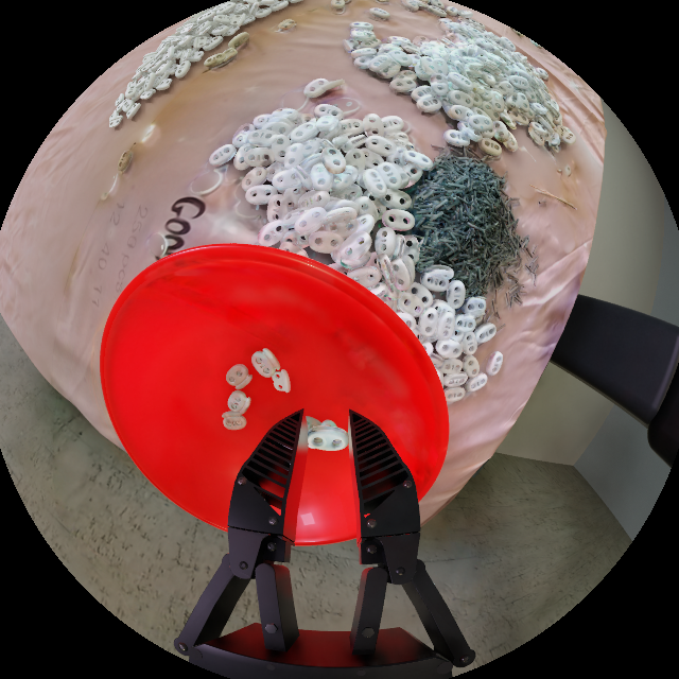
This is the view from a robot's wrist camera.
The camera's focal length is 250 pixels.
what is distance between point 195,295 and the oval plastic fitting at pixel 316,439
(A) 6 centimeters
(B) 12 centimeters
(B) 12 centimeters
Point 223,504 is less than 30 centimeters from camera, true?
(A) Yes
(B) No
(A) Yes
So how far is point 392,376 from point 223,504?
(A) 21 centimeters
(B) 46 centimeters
(A) 21 centimeters
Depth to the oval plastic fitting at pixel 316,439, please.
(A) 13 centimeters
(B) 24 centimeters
(A) 13 centimeters
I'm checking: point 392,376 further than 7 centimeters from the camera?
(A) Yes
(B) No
(A) Yes
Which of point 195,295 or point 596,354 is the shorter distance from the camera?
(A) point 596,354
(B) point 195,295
(B) point 195,295
